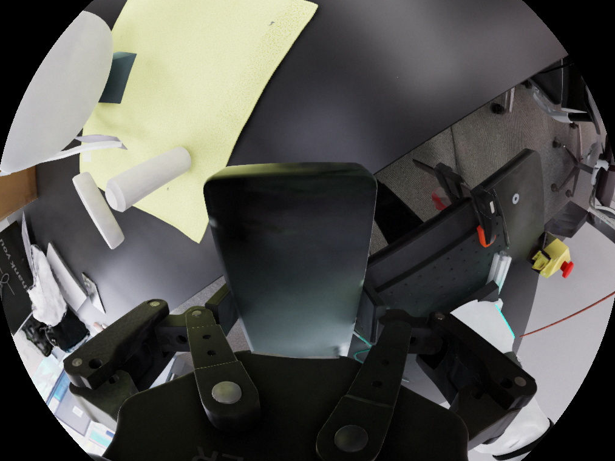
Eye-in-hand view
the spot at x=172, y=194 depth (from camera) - 267 millimetres
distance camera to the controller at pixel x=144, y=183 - 170 millimetres
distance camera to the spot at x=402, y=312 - 92 millimetres
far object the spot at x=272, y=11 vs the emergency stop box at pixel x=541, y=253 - the emergency stop box at pixel x=541, y=253
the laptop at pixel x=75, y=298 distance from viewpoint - 418 millimetres
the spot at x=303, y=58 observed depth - 191 millimetres
